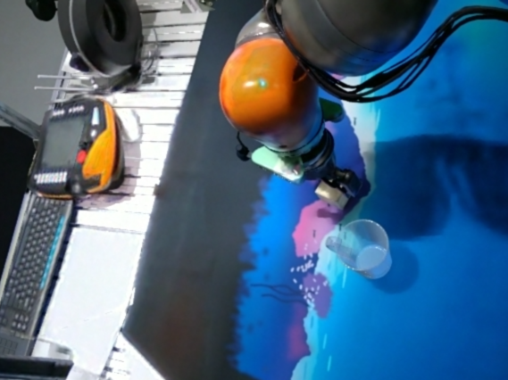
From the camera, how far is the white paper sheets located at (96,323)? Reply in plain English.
In camera coordinates, the white paper sheets located at (96,323) has a depth of 131.2 cm.
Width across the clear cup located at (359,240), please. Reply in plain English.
The clear cup located at (359,240) is roughly 9.0 cm across.
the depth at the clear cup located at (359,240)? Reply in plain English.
The camera sees the clear cup located at (359,240) at a depth of 106.4 cm.
